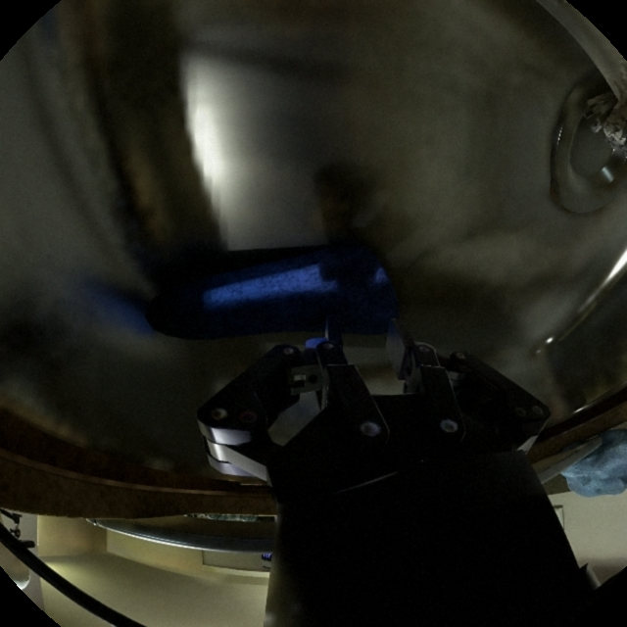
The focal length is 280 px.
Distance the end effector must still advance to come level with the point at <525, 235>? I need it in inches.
0.5in.
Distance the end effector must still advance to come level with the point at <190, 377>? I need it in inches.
0.6in.
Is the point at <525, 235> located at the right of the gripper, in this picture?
Yep.
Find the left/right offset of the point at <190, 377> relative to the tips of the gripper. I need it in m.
0.135m to the left.
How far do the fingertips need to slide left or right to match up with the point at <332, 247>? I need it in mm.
20mm to the left.
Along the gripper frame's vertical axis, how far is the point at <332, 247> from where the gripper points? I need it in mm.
52mm up.
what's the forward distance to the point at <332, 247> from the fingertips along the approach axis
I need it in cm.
0.6cm.
